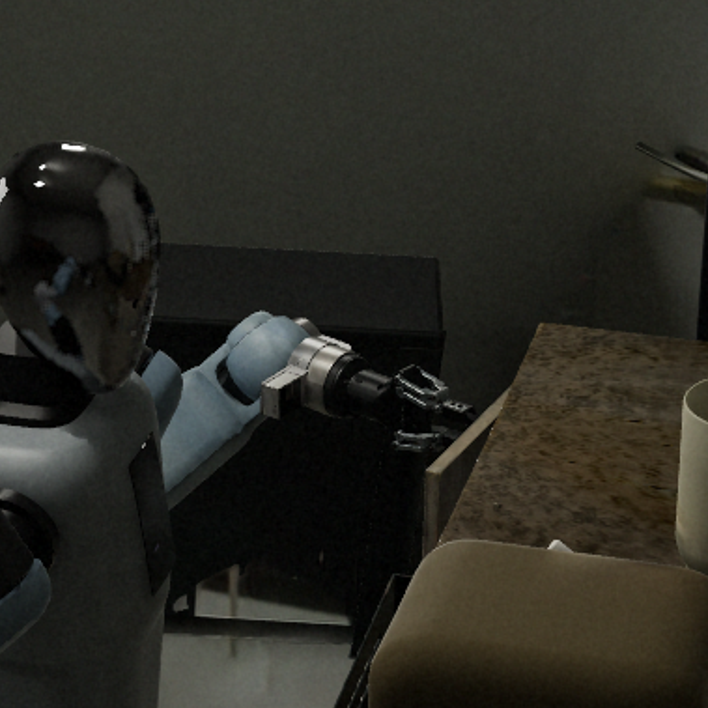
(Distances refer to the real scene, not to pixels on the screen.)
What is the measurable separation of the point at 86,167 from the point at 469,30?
1927mm

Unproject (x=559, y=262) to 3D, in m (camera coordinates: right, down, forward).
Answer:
(0.306, -0.136, 5.272)

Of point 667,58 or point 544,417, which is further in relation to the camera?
point 667,58

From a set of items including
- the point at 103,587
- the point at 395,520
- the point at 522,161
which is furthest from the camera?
the point at 522,161

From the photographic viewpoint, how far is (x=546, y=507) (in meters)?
3.42

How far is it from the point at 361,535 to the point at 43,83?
36.75 inches

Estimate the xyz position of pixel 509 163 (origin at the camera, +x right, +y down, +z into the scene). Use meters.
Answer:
(0.228, -0.281, 5.224)

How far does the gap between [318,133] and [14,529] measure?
6.813 ft

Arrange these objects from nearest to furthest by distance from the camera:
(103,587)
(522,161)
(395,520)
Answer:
1. (103,587)
2. (395,520)
3. (522,161)

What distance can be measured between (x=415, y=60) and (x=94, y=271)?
1959mm

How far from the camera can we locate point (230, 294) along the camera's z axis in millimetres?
4919

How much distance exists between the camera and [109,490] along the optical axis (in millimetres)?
3372

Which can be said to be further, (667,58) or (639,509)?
(667,58)

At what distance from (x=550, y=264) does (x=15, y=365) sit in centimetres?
200.6

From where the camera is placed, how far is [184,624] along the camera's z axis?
5032 millimetres

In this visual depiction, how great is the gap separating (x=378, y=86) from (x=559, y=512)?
74.79 inches

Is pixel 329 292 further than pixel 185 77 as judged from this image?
No

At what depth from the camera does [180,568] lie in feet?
16.24

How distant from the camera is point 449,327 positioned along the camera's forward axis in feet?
17.60

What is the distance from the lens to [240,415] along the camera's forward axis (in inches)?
151.59

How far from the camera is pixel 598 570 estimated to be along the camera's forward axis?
3.00m

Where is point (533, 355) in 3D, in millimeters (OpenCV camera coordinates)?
(188, 2, 3713)

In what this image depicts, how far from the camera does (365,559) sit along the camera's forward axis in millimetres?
4915
